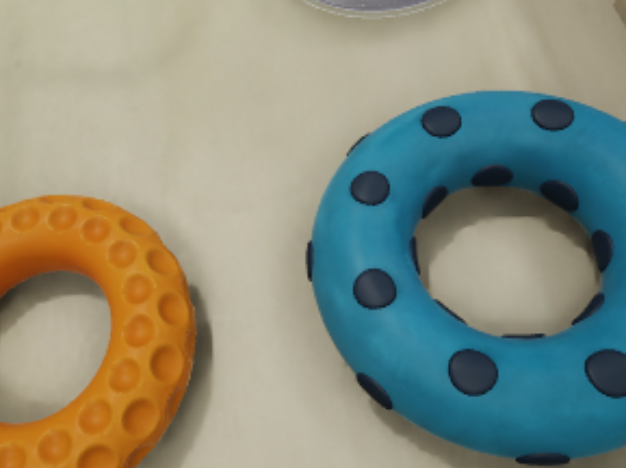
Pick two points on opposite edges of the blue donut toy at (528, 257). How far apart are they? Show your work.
Physical size ≈ 9.0 cm
Endpoints: (465, 448), (580, 104)
Size in pixels = √((580 - 465)² + (448 - 104)²) = 363 px
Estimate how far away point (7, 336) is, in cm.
19.5
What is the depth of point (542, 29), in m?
0.21
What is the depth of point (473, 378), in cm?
13.9
